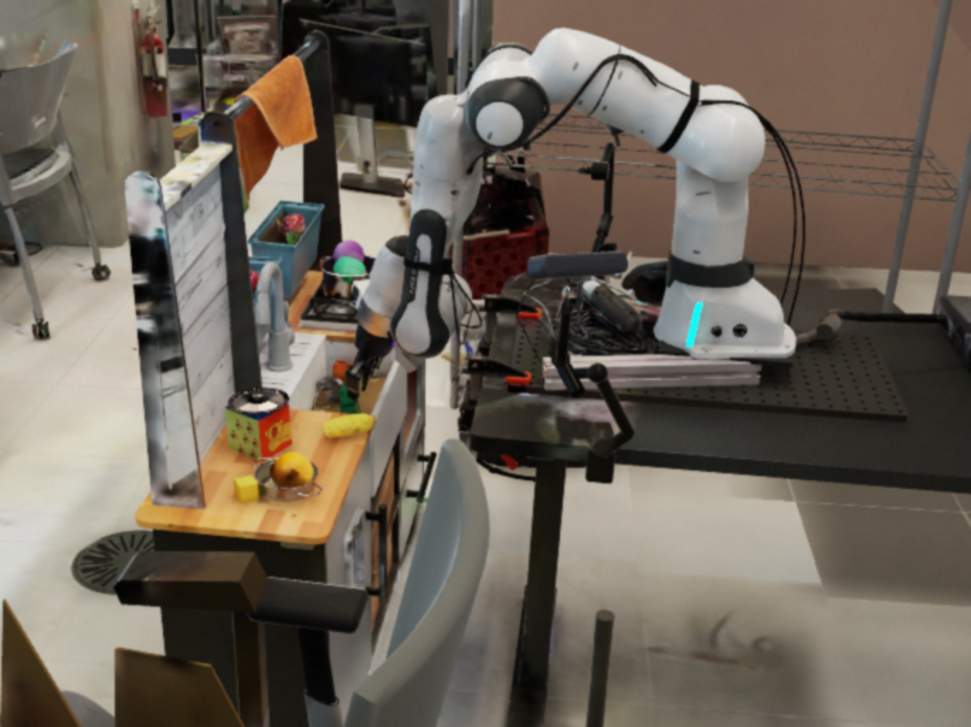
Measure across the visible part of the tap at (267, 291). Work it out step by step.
Real size ≈ 10.7 cm
Edge pixels: (266, 263), (270, 324)
Size in pixels = sqrt((270 - 266)^2 + (324 - 263)^2) = 61 px
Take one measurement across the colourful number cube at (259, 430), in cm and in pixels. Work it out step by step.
Real size ≈ 10.3 cm
Edge pixels: (227, 432), (290, 429)
Size in pixels = sqrt((290 - 227)^2 + (432 - 429)^2) = 63 px
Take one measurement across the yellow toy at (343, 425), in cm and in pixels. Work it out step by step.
Real size ≈ 9.0 cm
Edge pixels: (322, 429), (372, 421)
Size in pixels = sqrt((372 - 322)^2 + (429 - 421)^2) = 51 px
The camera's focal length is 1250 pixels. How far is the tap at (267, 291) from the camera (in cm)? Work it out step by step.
Depth = focal length * real size / size in pixels = 1250 * 10.7 / 61 = 219.3 cm
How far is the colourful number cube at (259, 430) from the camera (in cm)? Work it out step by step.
Depth = focal length * real size / size in pixels = 1250 * 10.3 / 63 = 204.4 cm
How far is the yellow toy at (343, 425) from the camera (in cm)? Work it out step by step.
Depth = focal length * real size / size in pixels = 1250 * 9.0 / 51 = 220.6 cm
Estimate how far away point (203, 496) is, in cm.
188.5
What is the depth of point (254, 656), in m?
1.464
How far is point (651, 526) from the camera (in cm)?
294.2
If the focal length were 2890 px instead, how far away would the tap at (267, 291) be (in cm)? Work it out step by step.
Depth = focal length * real size / size in pixels = 2890 * 10.7 / 61 = 506.9 cm
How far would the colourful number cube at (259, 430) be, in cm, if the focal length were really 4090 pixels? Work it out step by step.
Depth = focal length * real size / size in pixels = 4090 * 10.3 / 63 = 668.7 cm
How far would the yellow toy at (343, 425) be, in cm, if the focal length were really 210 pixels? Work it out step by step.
Depth = focal length * real size / size in pixels = 210 * 9.0 / 51 = 37.1 cm
